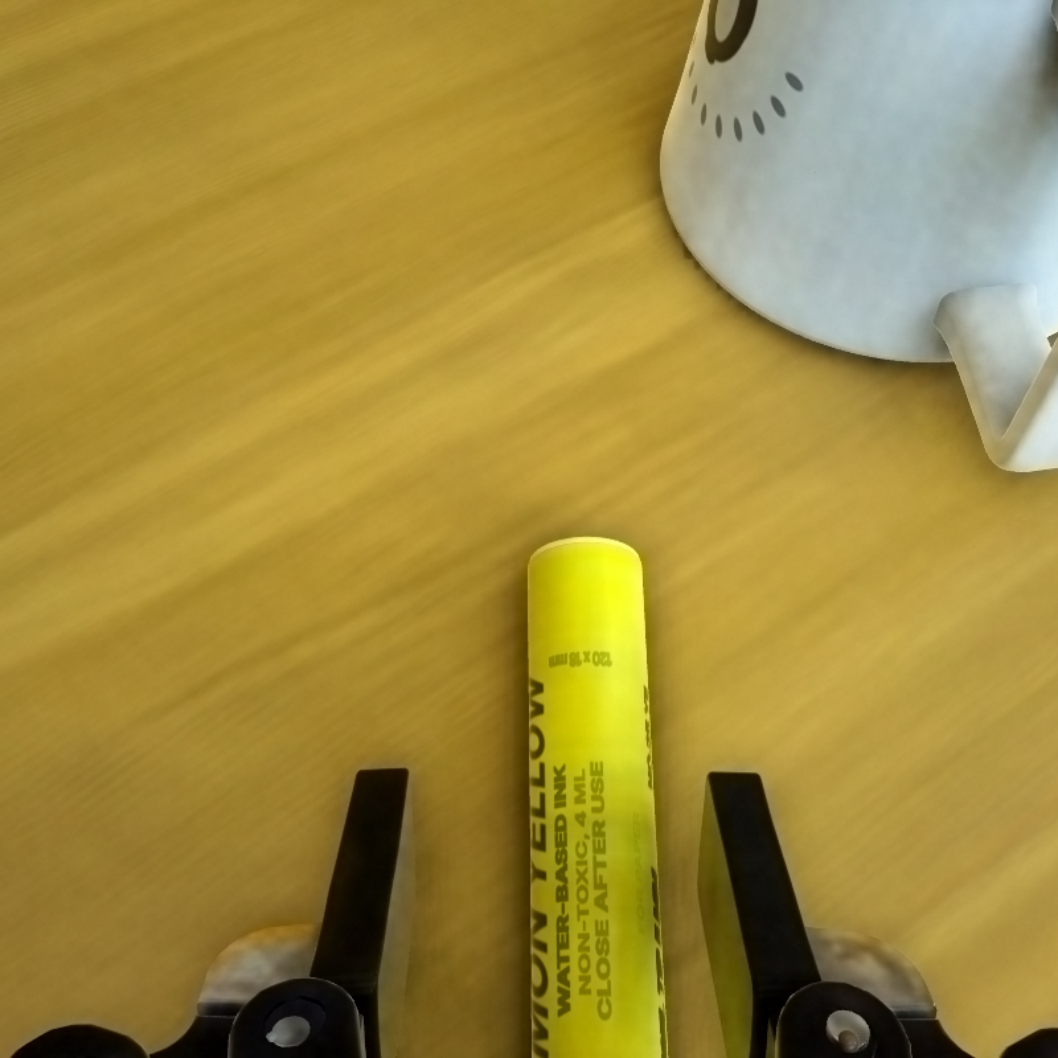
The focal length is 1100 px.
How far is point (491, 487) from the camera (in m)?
0.20
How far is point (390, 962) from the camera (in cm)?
12.4
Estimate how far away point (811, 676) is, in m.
0.18
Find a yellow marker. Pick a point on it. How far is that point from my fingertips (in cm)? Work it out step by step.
Where the fingertips would meet: at (555, 821), depth ~ 15.2 cm
Yellow marker: at (590, 889), depth ~ 14.5 cm
Ahead = object depth - fingertip depth = 14.5 - 15.2 = -0.7 cm
Right of the fingertips ~ 0.4 cm
Down from the fingertips ~ 0.7 cm
Straight-line distance = sqrt(ahead**2 + right**2 + down**2) = sqrt((-0.7)**2 + 0.4**2 + 0.7**2) = 1.1 cm
